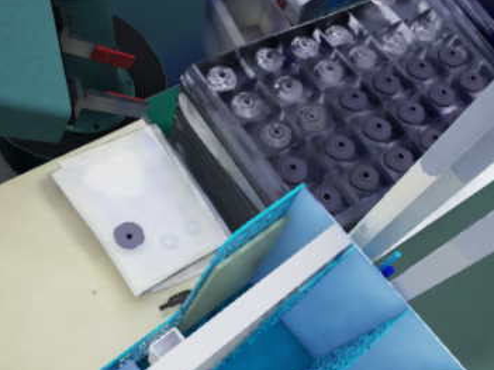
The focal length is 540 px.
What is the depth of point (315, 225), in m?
0.57
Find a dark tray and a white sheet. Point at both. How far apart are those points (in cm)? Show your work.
Dark tray: at (407, 2), depth ≈ 88.9 cm
White sheet: at (140, 162), depth ≈ 81.3 cm
Gap across the image ≈ 50.1 cm
Depth gap = 88.9 − 81.3 = 7.6 cm
Total distance = √(gap across the image² + depth gap²) = √(50.1² + 7.6²) = 50.7 cm
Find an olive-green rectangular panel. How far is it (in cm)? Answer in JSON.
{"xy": [251, 256], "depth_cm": 62.8}
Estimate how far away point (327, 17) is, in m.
0.82
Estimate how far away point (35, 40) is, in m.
0.45
